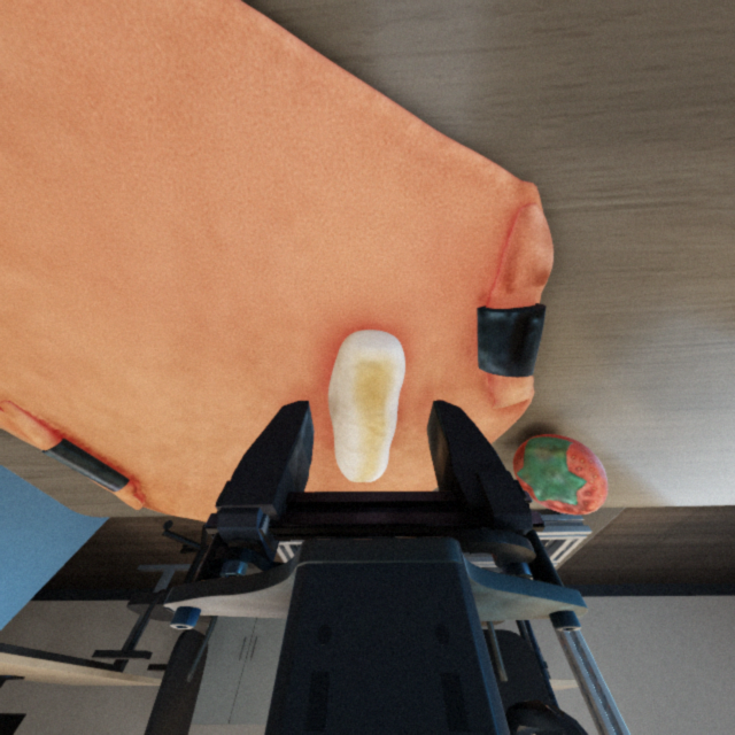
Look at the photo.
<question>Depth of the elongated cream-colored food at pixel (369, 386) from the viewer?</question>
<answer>The elongated cream-colored food at pixel (369, 386) has a depth from the camera of 0.100 meters.</answer>
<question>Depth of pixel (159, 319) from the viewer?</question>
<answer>Pixel (159, 319) has a depth from the camera of 0.106 meters.</answer>
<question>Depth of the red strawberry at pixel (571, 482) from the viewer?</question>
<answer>The red strawberry at pixel (571, 482) has a depth from the camera of 0.122 meters.</answer>
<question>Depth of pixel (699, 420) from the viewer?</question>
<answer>Pixel (699, 420) has a depth from the camera of 0.145 meters.</answer>
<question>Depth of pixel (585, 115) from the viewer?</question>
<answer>Pixel (585, 115) has a depth from the camera of 0.072 meters.</answer>
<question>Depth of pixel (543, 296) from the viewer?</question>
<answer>Pixel (543, 296) has a depth from the camera of 0.103 meters.</answer>
